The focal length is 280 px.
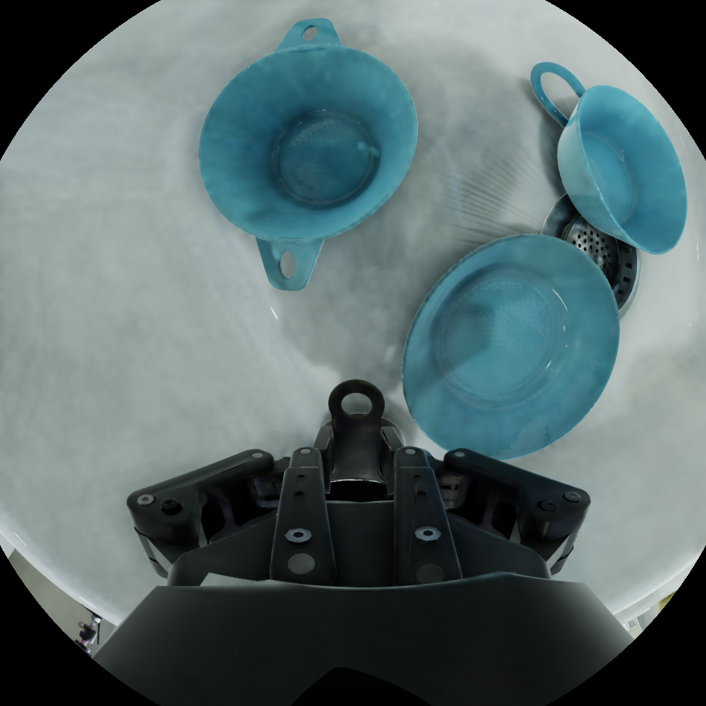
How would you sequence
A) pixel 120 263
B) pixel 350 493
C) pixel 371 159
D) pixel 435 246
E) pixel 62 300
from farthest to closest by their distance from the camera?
pixel 350 493
pixel 435 246
pixel 371 159
pixel 120 263
pixel 62 300

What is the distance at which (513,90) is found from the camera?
0.096 meters

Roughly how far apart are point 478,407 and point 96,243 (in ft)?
0.848

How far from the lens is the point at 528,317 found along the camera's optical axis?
161 mm

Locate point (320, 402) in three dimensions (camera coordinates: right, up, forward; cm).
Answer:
(-2.5, -3.8, 21.0)

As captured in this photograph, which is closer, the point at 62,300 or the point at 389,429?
the point at 62,300

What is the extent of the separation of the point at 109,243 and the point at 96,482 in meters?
0.111

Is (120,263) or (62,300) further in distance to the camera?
(120,263)

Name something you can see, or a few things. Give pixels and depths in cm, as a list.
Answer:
- light blue cup (622, 192): 10.3 cm
- light blue bowl (293, 180): 14.2 cm

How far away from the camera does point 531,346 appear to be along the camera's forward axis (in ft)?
0.555

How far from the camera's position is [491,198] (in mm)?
136

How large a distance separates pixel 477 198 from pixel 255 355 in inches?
6.91

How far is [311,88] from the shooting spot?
0.321 ft

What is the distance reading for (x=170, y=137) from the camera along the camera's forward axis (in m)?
0.114

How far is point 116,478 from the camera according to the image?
0.074m

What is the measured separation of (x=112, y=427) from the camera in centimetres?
8.1

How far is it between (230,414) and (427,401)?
0.394 feet

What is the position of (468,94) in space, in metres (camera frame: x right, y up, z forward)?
(0.070, 0.157, 0.105)
